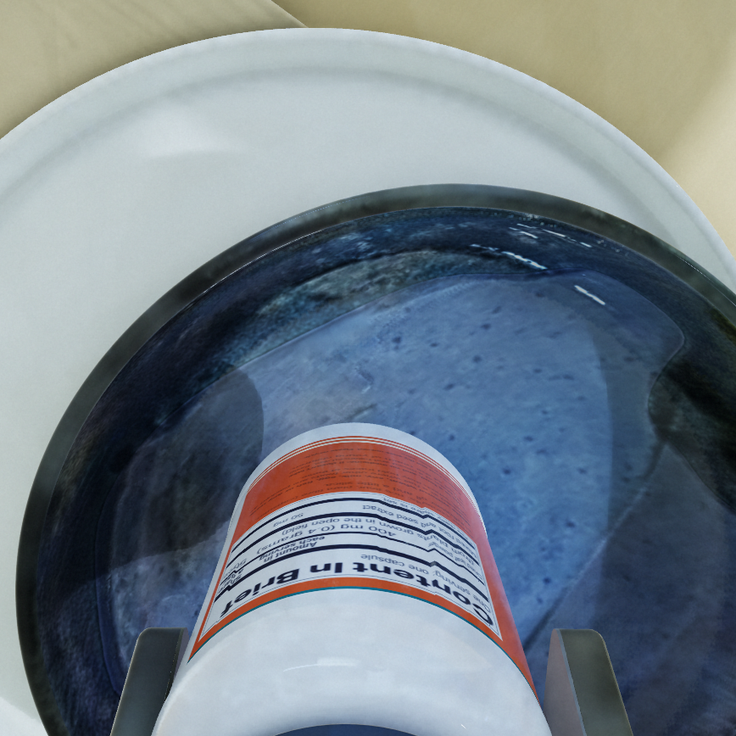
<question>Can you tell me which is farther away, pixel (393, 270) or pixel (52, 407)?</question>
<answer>Pixel (52, 407).</answer>
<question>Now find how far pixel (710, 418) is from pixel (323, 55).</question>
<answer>About 5.2 inches.</answer>
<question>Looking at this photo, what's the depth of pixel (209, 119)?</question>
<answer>About 9.1 inches.</answer>
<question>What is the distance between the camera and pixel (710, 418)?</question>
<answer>About 8.8 inches.</answer>
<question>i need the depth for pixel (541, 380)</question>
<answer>About 9.3 inches.</answer>
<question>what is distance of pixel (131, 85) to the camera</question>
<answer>About 8.8 inches.</answer>
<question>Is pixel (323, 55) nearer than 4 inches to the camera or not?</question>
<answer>No.</answer>
